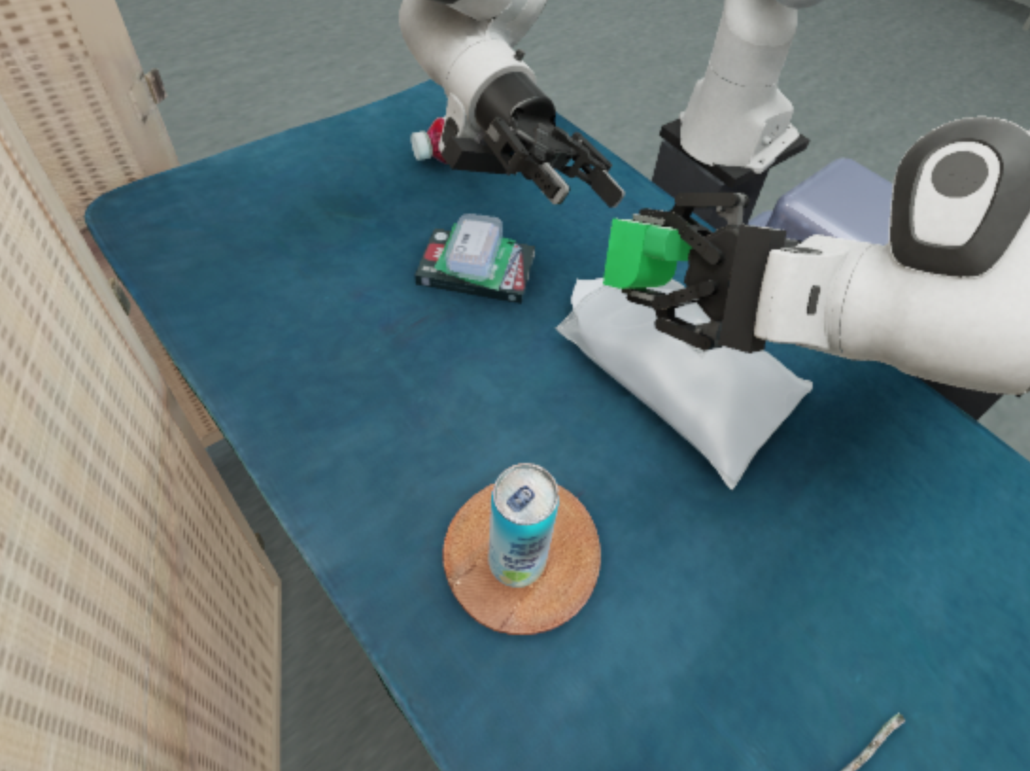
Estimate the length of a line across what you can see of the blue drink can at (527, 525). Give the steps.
Actual size ≈ 5.3 cm
Edge pixels: (489, 522), (553, 527)
Size in the image = √((553 - 489)² + (527 - 522)²) = 64 px
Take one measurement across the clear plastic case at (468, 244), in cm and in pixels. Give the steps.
Actual size ≈ 6.4 cm
Edge pixels: (449, 240), (496, 251)
Size in the image = √((496 - 449)² + (251 - 240)²) = 48 px
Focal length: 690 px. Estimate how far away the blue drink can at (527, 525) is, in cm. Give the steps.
Distance from the camera = focal length × actual size / size in the image = 690 × 5.3 / 64 = 57.1 cm
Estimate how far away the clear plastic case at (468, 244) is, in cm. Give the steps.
Distance from the camera = focal length × actual size / size in the image = 690 × 6.4 / 48 = 92.0 cm
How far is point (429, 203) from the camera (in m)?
1.02
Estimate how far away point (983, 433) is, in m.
0.85
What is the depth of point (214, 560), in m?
0.93
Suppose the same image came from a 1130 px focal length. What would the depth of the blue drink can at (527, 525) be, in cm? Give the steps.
Distance from the camera = focal length × actual size / size in the image = 1130 × 5.3 / 64 = 93.6 cm
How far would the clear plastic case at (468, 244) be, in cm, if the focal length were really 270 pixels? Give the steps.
Distance from the camera = focal length × actual size / size in the image = 270 × 6.4 / 48 = 36.0 cm
